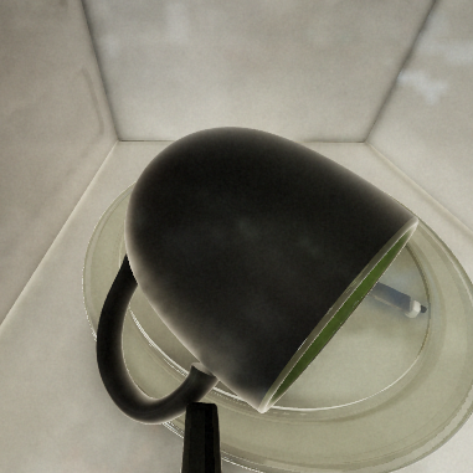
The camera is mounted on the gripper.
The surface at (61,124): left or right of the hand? left
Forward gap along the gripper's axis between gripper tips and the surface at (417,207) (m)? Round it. 0.15 metres
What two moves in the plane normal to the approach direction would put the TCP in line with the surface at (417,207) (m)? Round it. right by 0.21 metres and up by 0.06 metres
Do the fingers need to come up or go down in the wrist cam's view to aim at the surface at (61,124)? up
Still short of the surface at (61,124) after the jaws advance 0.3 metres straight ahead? no
